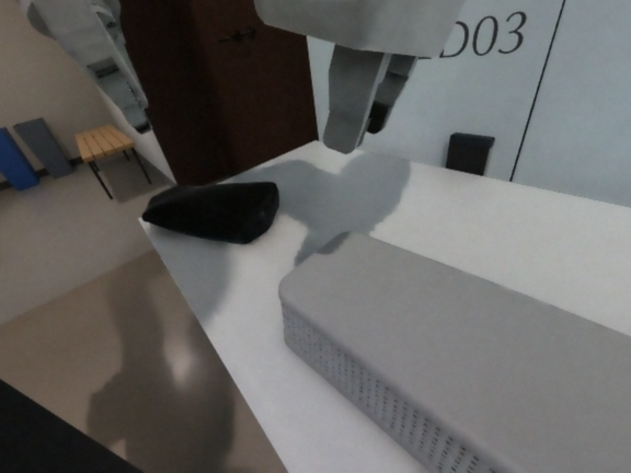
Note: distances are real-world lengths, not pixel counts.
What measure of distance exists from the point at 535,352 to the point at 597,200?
28.8 cm

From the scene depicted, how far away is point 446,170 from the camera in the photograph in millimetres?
434

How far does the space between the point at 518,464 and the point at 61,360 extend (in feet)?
5.34

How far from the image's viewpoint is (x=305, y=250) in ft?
1.06

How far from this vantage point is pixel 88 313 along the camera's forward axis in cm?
133.0

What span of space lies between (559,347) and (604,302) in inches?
5.26

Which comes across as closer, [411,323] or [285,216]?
[411,323]

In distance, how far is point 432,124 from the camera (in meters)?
0.43

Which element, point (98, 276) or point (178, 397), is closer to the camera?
point (178, 397)

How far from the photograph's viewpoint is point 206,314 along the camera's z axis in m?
0.26

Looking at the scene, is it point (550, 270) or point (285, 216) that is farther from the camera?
point (285, 216)

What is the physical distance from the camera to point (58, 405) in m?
0.96

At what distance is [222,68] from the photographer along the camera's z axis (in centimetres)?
172.3

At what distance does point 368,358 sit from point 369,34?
13.6 centimetres

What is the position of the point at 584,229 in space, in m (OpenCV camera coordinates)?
(0.255, -0.007, 0.298)

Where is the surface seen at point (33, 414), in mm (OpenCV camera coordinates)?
(-405, 254, 360)

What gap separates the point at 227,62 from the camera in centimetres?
165.3
